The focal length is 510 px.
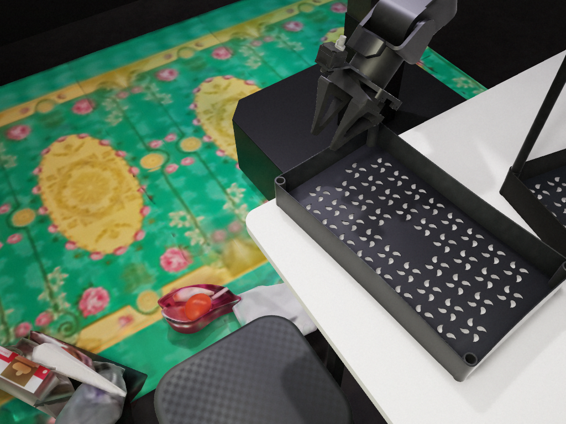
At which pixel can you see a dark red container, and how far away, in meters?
(199, 305), 1.311 meters

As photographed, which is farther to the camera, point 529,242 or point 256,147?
point 256,147

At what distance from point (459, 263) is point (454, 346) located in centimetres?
11.4

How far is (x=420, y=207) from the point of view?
2.321 ft

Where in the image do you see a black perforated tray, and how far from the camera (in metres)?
[431, 179], 0.722 metres

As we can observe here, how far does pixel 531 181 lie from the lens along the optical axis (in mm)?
729

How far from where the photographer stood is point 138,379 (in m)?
1.28

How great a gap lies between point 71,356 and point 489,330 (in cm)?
97.9

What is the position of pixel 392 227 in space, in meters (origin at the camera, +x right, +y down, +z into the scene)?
(0.148, 0.021, 0.688)

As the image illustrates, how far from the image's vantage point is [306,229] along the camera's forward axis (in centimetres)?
68.5

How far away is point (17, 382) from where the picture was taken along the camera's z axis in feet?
3.57

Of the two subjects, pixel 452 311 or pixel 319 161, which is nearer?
pixel 452 311

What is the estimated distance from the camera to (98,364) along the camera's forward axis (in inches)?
49.22

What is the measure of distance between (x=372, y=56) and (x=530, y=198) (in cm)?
27.8

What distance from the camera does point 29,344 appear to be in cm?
130.0

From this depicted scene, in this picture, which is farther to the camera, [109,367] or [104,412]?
[109,367]

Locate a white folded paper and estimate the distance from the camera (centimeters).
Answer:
(74,367), 115.6 centimeters

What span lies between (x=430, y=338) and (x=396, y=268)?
11.1 cm

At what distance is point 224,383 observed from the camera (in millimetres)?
834

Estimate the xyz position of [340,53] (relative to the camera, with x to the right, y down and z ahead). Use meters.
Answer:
(0.066, -0.182, 0.585)
